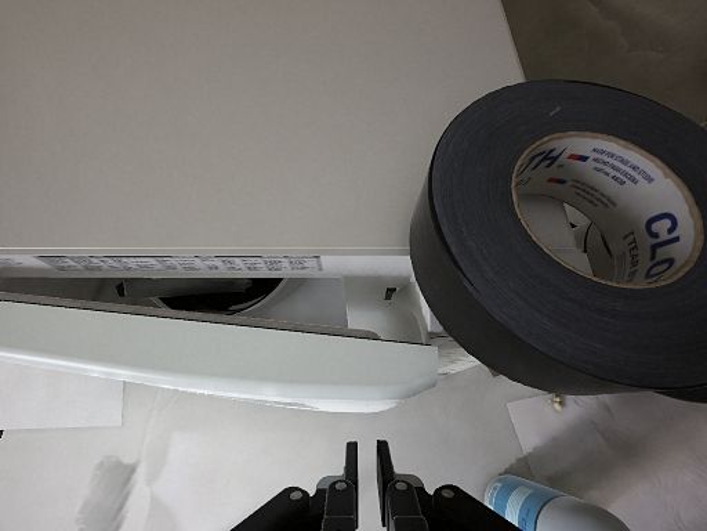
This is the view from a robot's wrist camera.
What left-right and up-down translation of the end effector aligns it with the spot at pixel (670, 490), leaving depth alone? right 14.2 in, then down 6.0 in
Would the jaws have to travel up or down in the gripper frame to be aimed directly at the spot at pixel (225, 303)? up
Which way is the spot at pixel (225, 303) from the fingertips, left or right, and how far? left 6.9 in
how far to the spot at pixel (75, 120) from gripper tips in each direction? left 8.2 in, then up 8.3 in, then forward 2.0 in
